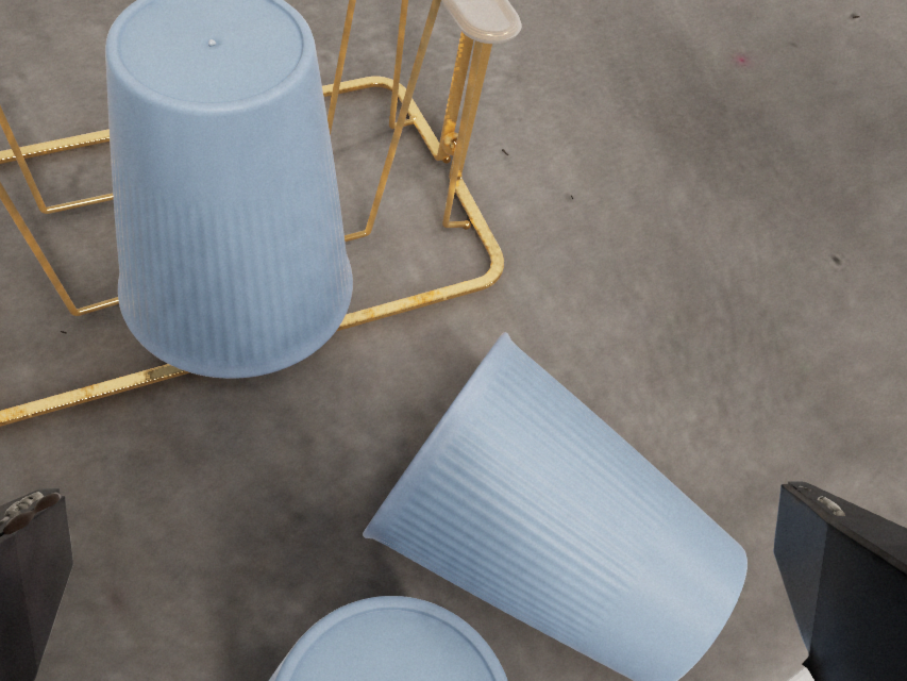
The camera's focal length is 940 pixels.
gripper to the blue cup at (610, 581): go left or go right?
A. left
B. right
B
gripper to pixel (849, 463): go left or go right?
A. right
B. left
A
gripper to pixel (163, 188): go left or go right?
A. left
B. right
A
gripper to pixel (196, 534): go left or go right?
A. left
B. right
A
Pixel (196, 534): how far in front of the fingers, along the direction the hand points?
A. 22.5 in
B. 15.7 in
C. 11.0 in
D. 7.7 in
D
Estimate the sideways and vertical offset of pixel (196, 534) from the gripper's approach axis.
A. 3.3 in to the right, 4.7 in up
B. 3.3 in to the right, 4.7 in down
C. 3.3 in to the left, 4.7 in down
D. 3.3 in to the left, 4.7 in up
C
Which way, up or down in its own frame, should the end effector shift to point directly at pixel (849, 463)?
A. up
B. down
B
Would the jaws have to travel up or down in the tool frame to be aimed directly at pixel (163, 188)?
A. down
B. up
B
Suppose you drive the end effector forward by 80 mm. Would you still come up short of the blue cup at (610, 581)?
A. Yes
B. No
A
